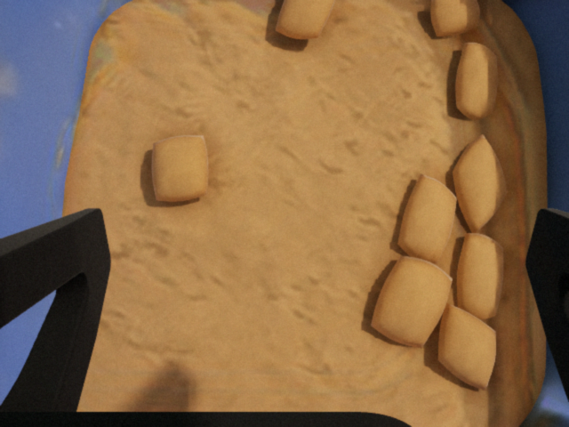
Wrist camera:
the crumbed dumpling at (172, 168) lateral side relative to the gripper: left
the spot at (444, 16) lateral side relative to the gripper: right
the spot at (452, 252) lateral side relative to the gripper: right
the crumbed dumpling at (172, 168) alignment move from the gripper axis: left by 5.5 centimeters, down by 4.8 centimeters
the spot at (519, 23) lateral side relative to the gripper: right
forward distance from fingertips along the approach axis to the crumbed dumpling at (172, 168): 12.4 centimeters
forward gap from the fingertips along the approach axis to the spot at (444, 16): 18.2 centimeters
